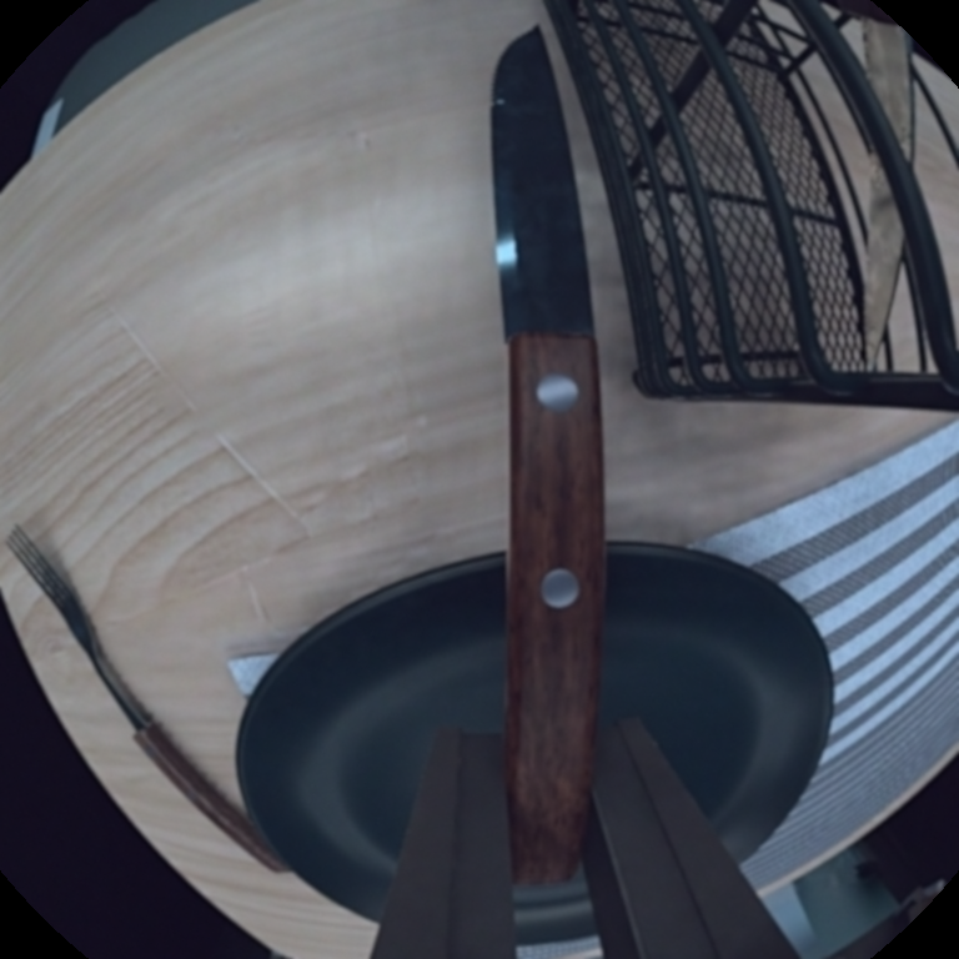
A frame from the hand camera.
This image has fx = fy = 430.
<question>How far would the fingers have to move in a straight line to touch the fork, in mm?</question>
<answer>163 mm.</answer>
